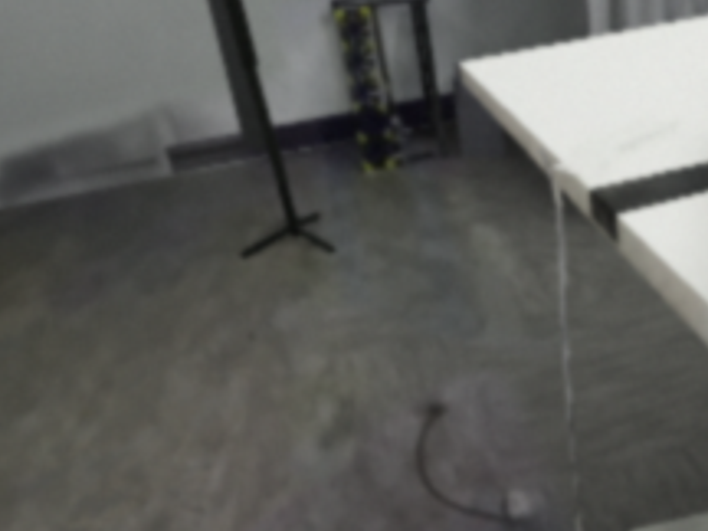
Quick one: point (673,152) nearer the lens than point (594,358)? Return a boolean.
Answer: True
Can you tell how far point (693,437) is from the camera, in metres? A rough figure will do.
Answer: 1.4m.
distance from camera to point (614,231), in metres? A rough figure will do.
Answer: 0.5m.
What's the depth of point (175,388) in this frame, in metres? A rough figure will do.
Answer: 1.9m.
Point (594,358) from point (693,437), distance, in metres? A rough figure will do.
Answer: 0.3m.
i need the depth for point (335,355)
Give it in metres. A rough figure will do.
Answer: 1.9m.
